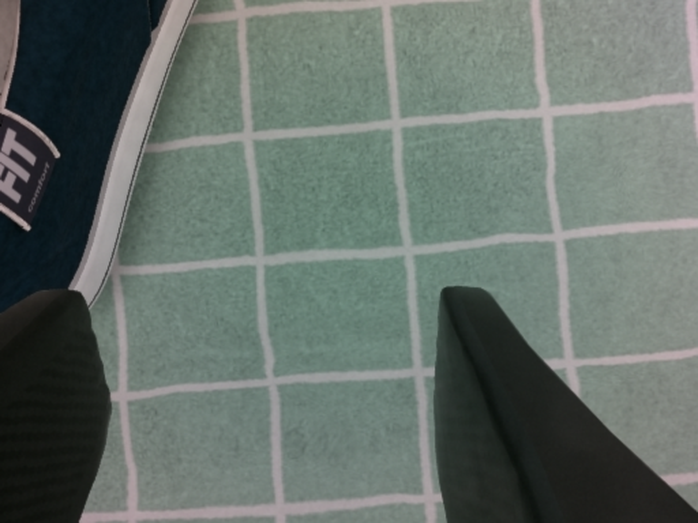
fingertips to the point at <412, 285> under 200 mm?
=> Yes.
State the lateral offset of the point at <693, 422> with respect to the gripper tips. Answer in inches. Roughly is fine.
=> Something like 5 in to the right.
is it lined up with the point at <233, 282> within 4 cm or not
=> No.
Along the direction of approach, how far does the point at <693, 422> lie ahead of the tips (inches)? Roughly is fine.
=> About 3 in, forward only.
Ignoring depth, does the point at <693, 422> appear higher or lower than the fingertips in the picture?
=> The point at <693, 422> is lower in the picture.
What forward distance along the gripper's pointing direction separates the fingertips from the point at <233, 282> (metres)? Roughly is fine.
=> Still 0.11 m.
